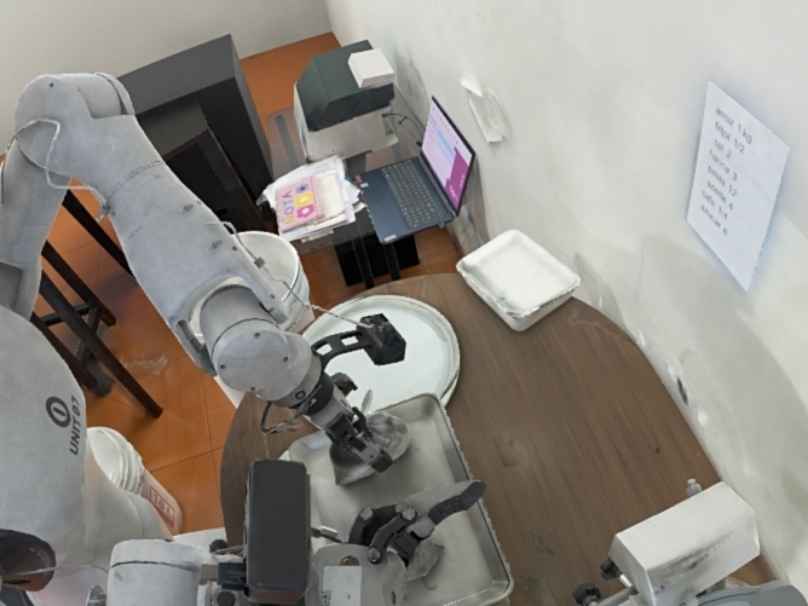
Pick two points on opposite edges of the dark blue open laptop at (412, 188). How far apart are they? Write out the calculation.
True size ≈ 37.7 cm
Endpoints: (375, 227), (464, 137)
Apparent size = sqrt((464 - 375)^2 + (227 - 137)^2) = 127 px
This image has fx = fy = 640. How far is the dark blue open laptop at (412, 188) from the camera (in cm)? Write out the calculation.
Depth = focal length * true size / apparent size = 640 * 37.7 / 127 = 190.0 cm
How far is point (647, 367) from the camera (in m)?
1.05
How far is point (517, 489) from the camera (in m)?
0.96
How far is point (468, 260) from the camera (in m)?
1.21
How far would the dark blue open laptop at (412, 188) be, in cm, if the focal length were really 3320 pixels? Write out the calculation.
Depth = focal length * true size / apparent size = 3320 * 37.7 / 127 = 985.5 cm
